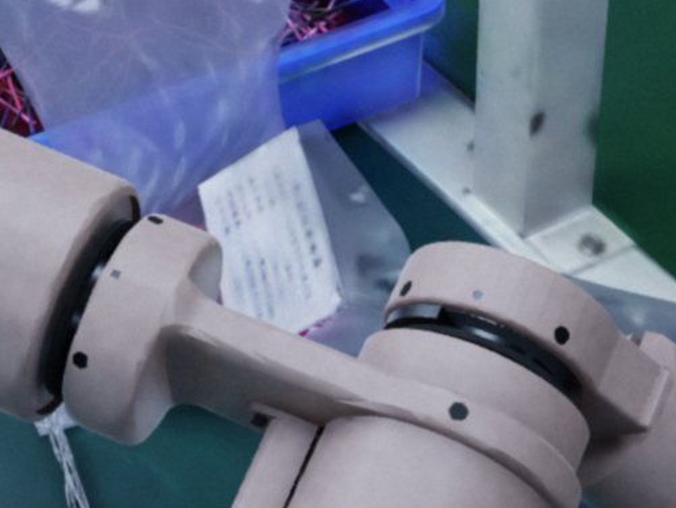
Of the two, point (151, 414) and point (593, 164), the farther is point (593, 164).
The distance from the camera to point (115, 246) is 18.2 inches.
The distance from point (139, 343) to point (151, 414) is 1.3 inches.
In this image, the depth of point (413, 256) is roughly 18.5 inches.
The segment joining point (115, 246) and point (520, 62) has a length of 14.4 inches.
